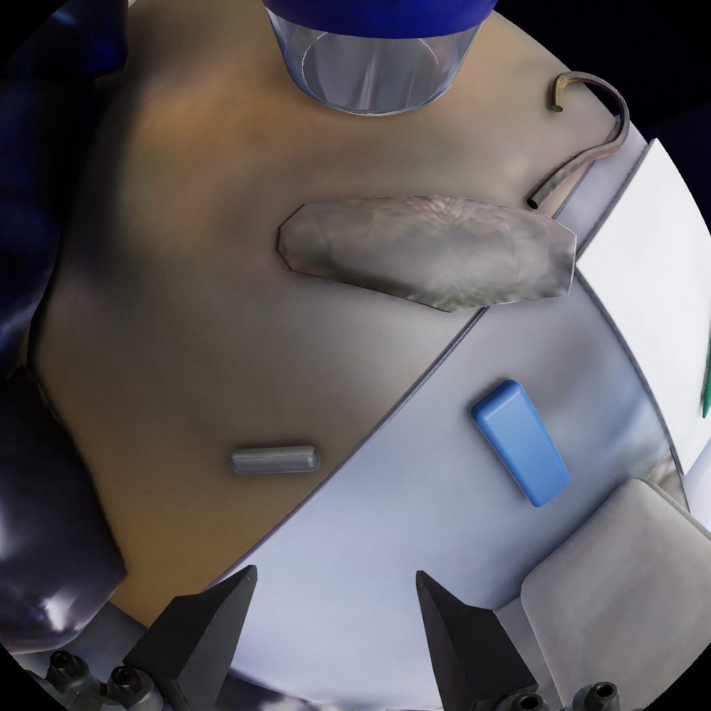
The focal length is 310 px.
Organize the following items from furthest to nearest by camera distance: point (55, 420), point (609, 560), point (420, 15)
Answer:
point (55, 420) > point (609, 560) > point (420, 15)

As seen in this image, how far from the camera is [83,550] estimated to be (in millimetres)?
111

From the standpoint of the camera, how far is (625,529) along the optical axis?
0.101 m

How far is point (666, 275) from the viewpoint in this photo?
99mm

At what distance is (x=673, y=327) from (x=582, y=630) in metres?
0.159

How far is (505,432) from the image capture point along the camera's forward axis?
10.9 centimetres

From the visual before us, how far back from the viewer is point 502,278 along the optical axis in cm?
10.1

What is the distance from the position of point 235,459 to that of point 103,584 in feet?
0.539

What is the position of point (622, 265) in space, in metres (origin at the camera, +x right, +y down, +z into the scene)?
(0.117, -0.039, 0.099)

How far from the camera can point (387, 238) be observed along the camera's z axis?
0.099 metres

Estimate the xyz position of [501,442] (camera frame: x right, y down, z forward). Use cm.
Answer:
(5.6, 3.4, 10.9)

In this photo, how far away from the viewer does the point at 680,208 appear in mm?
90

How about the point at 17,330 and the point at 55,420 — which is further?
the point at 55,420

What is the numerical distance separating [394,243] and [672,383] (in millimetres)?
172

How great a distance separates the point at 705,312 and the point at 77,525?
38.6 cm

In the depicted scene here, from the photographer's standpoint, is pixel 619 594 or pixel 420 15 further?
pixel 619 594

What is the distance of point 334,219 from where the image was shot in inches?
3.87
